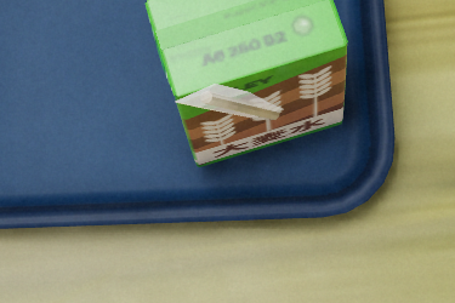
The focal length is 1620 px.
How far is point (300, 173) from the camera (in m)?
0.640
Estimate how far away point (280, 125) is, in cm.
61.6
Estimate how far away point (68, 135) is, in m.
0.656
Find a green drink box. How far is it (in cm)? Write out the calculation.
Location: (289, 68)
Opposite edges: (169, 84), (344, 30)
Size in the image = √((344 - 169)² + (84 - 30)²) = 183 px
Physical size ≈ 6.2 cm
Depth = focal length · physical size / size in the image = 1620 · 6.2 / 183 = 54.9 cm
